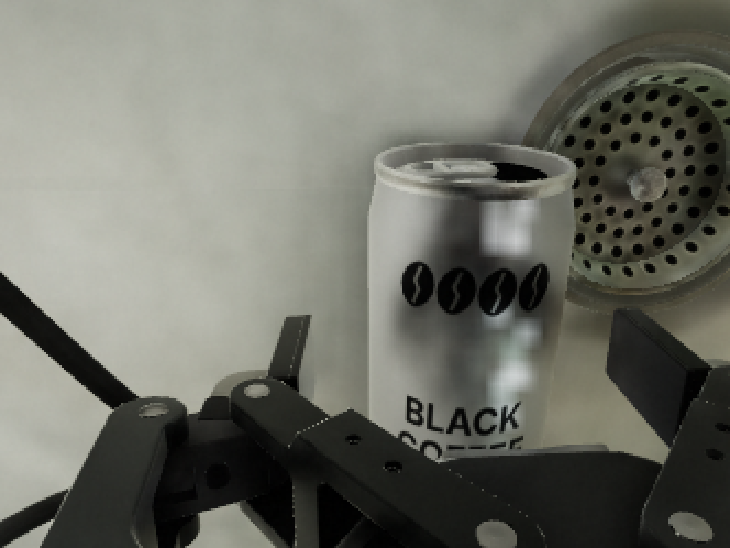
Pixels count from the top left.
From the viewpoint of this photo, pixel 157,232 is 7.2 in away.
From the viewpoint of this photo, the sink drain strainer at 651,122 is 7.5 in away.
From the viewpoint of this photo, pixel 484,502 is 2.9 in away.
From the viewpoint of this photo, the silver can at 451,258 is 5.1 in away.
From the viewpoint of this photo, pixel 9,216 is 7.0 in away.
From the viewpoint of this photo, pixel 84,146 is 6.8 in away.
